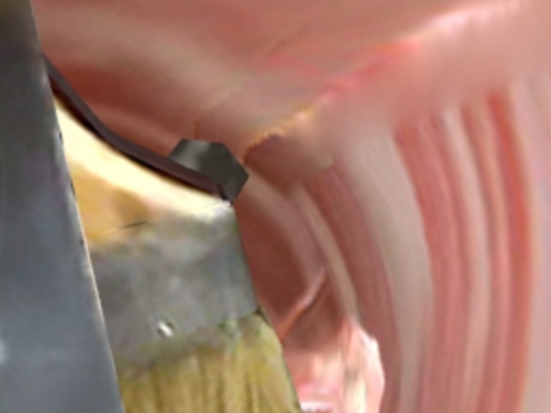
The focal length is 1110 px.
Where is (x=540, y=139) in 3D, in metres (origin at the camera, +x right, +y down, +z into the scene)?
(0.044, -0.011, 0.187)

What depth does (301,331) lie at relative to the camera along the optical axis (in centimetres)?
30.8

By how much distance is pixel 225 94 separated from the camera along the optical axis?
1.041 feet

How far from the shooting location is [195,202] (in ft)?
0.856

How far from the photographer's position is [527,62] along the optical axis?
0.191 meters

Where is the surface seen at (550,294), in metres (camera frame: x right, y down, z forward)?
(0.042, 0.013, 0.173)

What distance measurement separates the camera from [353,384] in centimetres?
28.2

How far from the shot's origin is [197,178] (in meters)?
0.267

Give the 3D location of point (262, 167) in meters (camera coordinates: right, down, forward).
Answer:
(-0.004, -0.012, 0.328)

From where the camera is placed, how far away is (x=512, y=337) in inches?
7.18

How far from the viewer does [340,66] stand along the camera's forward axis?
0.872 ft

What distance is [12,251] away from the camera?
0.250 metres
